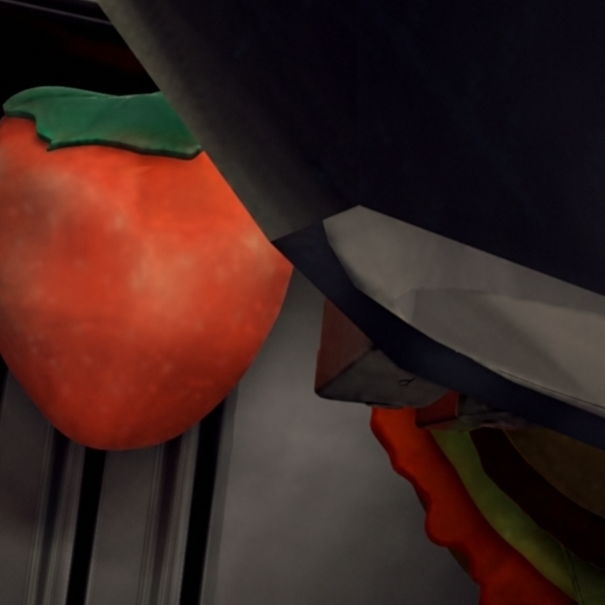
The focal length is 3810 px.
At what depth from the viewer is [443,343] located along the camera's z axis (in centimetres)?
26.1

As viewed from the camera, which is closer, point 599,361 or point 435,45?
point 435,45

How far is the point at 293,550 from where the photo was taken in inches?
23.27

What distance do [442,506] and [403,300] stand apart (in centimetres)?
29.4

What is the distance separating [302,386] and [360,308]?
0.340 m

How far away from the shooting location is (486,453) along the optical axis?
533 mm

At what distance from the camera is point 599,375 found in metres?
0.260

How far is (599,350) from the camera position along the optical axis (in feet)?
0.833

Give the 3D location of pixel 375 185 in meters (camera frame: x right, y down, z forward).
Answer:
(0.004, -0.007, 0.233)

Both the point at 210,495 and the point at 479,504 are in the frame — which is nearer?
the point at 479,504

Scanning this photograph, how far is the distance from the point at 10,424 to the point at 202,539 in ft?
0.114

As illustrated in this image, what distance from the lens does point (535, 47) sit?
0.720 feet

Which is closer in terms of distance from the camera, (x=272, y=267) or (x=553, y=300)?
(x=553, y=300)

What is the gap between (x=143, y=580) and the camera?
0.582 meters

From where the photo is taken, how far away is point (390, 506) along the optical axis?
599 millimetres

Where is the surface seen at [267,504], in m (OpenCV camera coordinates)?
(-0.006, 0.031, 0.594)
